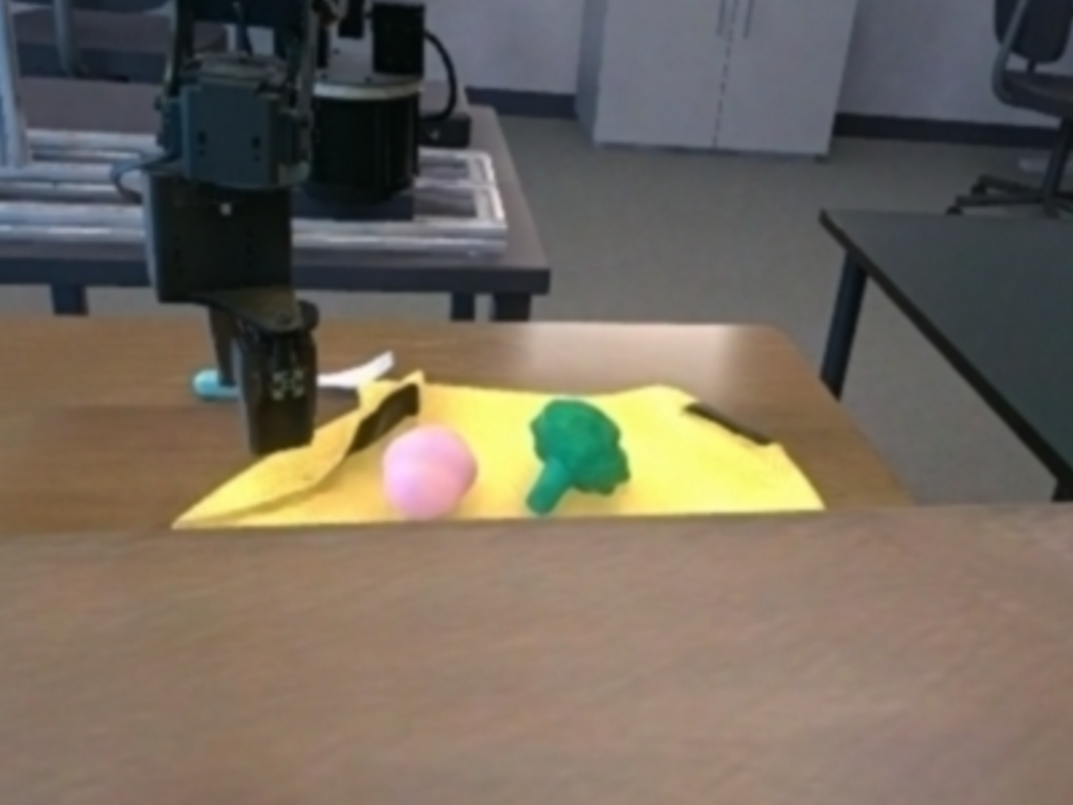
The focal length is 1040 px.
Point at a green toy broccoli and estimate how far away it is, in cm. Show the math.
Location: (591, 452)
Endpoints: (578, 400), (578, 491)
Size in the image = 491 - 400 = 91 px
Real size ≈ 4.4 cm
Distance from the camera = focal length * real size / size in the image = 1040 * 4.4 / 91 = 50.3 cm
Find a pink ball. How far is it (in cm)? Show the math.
Location: (435, 470)
Endpoints: (394, 504), (461, 437)
Size in the image = sqrt((461 - 394)^2 + (504 - 437)^2) = 95 px
Real size ≈ 4.1 cm
Distance from the camera = focal length * real size / size in the image = 1040 * 4.1 / 95 = 44.9 cm
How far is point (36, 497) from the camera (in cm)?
45.9
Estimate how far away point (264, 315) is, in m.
0.36
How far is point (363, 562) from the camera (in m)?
0.25
